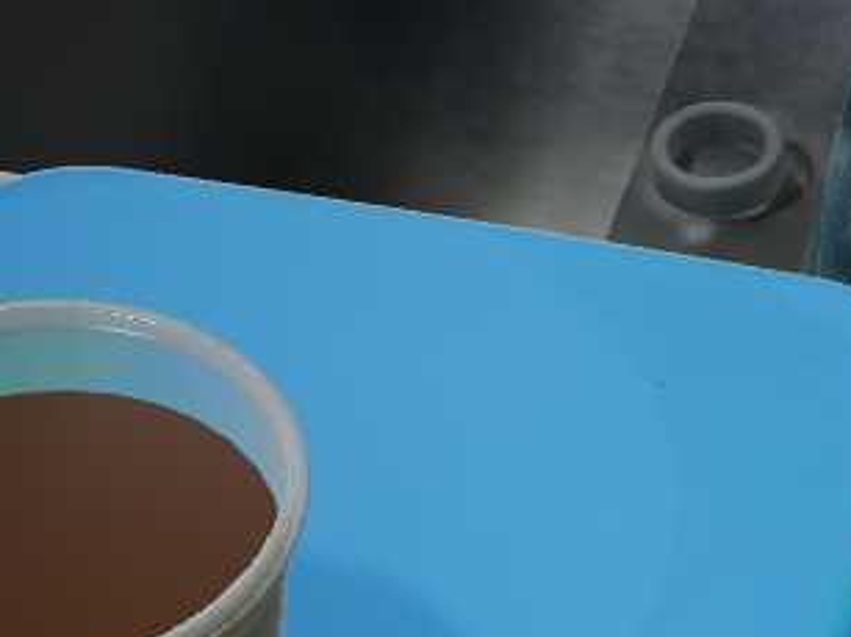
the seal ring physical width ... 0.022 meters
